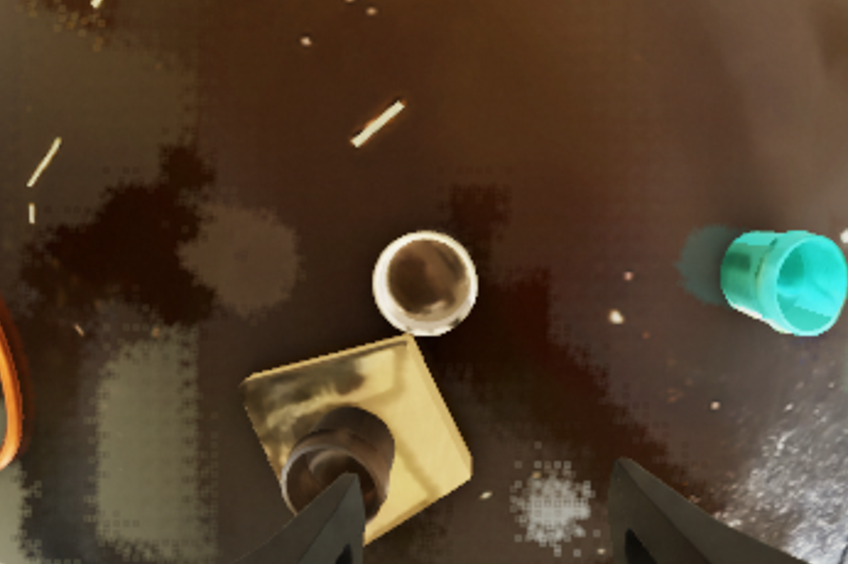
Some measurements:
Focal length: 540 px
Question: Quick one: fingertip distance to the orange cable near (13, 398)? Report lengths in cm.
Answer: I estimate 24.6cm.

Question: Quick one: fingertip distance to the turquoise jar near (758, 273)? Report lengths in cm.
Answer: I estimate 11.6cm.

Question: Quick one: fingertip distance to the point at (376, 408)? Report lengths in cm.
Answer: I estimate 8.7cm.

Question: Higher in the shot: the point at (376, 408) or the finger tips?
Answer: The point at (376, 408) is higher in the shot.

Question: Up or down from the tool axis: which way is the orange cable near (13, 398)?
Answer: You'd move down.

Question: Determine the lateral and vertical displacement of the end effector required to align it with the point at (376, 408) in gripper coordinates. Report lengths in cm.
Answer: It's 3.5cm left and 3.1cm down.

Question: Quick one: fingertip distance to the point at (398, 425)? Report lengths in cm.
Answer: I estimate 8.5cm.

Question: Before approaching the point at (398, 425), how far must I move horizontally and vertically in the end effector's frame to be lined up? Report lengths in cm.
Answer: It's 2.8cm left and 3.7cm down in the gripper's frame.

